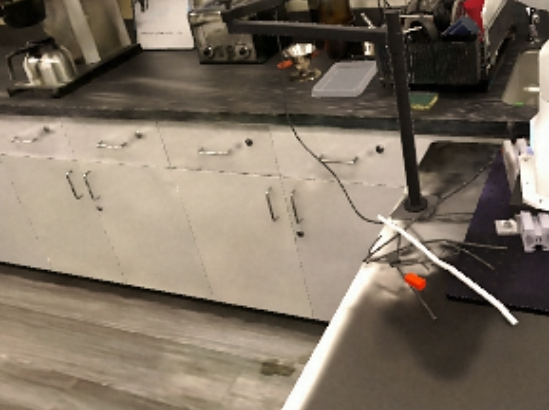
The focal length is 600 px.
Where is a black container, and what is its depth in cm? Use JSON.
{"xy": [424, 63], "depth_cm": 150.1}
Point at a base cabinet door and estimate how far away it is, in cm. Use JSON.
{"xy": [133, 232], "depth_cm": 214.9}
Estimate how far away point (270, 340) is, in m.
2.09
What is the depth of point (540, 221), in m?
0.97
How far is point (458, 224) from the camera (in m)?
1.09
